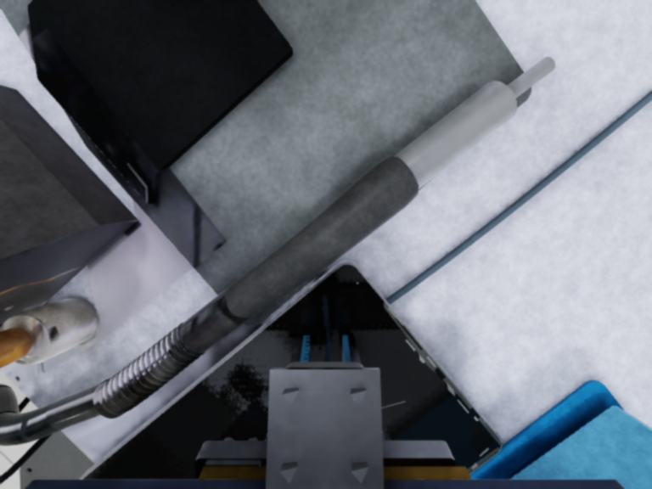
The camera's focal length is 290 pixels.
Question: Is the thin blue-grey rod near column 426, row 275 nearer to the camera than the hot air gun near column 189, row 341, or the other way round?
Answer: Going with the hot air gun.

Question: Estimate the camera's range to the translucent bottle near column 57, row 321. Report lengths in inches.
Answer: Its depth is about 6.5 inches.

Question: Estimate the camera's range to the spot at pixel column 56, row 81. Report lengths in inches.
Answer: Looks like 6.3 inches.

